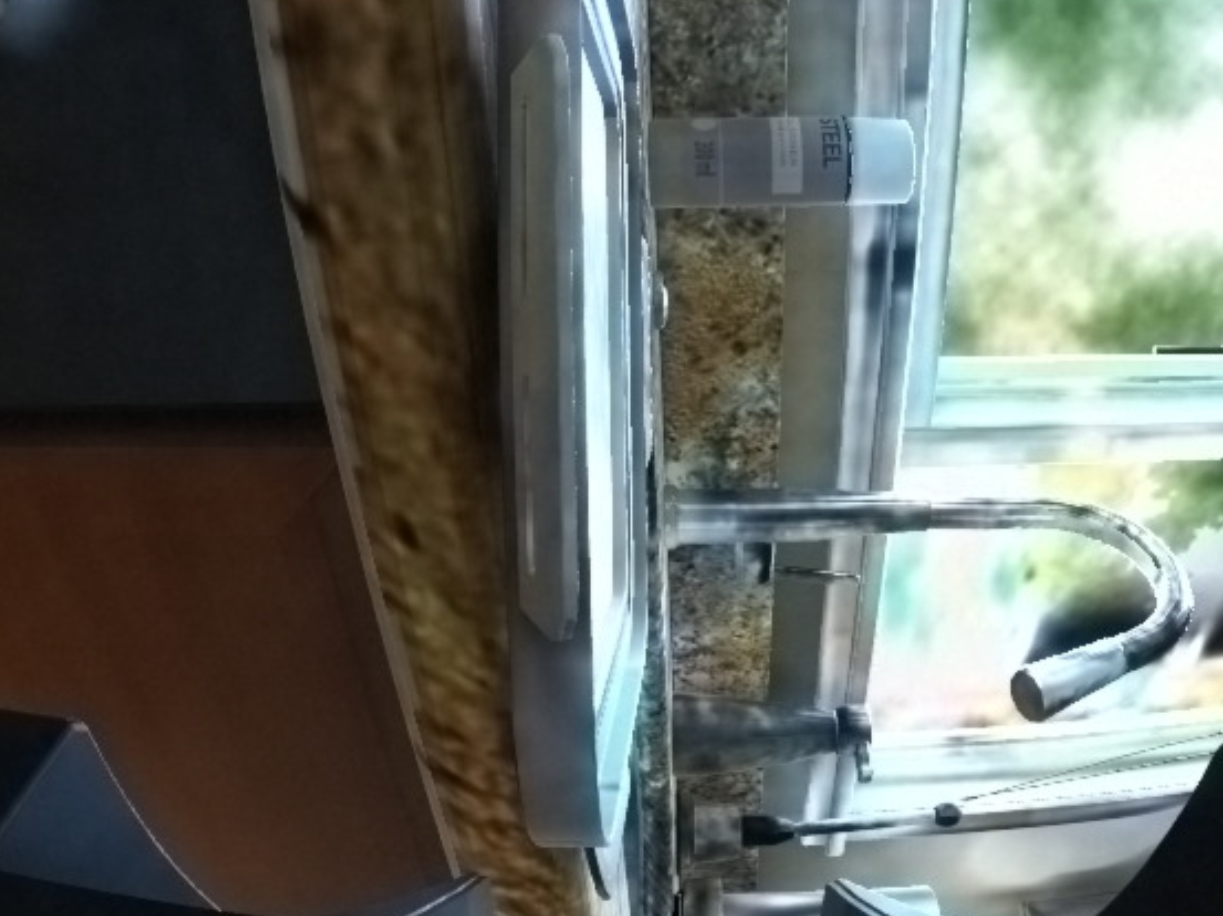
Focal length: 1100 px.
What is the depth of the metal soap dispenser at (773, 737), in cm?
109.4
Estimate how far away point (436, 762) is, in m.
0.208
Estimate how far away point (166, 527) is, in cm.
21.6
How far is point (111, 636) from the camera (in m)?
0.235
